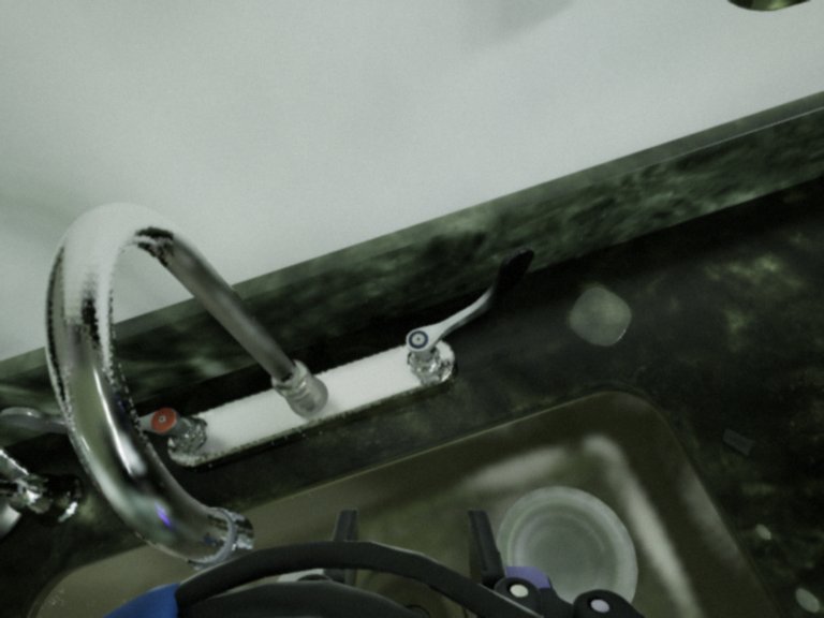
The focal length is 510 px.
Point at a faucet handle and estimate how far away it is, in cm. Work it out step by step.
Position in the image: (439, 330)
Edge pixels: (410, 351), (534, 253)
Span in pixels = sqrt((534 - 410)^2 + (351 - 253)^2) = 158 px
Actual span ≈ 11.7 cm
Depth = focal length * actual span / span in pixels = 510 * 11.7 / 158 = 37.8 cm
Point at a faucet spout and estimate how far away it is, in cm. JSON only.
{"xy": [85, 342], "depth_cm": 15.2}
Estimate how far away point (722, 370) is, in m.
0.412
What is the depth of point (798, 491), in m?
0.363
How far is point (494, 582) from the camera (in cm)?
13.7
